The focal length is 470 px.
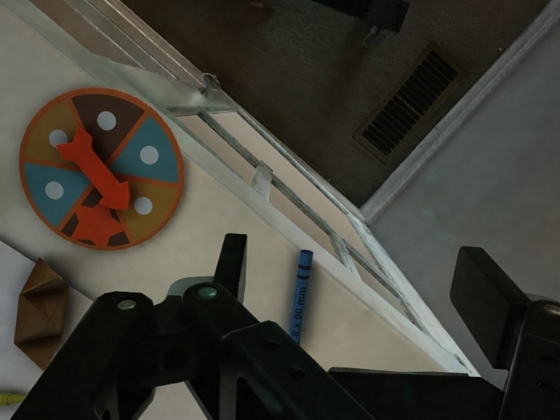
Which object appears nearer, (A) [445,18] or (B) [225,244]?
(B) [225,244]

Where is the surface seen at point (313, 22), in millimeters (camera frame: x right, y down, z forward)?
(92, -509, 1287)

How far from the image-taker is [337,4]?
1.177 m

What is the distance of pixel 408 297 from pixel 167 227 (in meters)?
0.493

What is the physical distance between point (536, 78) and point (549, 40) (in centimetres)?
17.9

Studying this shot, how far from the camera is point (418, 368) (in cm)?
31.2

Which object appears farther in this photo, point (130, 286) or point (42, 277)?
point (130, 286)

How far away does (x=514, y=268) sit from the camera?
0.696m

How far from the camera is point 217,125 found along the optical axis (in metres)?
0.629

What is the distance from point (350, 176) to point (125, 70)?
39.53 inches

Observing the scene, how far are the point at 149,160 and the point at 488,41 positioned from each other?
1.280 metres

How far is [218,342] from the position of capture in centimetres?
10.0

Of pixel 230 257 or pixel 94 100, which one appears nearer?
pixel 230 257

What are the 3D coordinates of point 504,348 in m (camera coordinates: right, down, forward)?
(0.062, 0.038, 0.130)

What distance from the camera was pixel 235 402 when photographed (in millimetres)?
96

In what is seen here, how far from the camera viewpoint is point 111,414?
0.093m

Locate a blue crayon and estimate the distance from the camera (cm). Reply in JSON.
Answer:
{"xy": [297, 335], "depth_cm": 29.8}

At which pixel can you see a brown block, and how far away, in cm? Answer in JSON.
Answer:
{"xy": [41, 297], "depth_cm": 28.4}

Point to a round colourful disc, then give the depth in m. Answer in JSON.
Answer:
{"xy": [102, 148], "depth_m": 0.279}

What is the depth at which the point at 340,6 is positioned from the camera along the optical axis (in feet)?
3.868
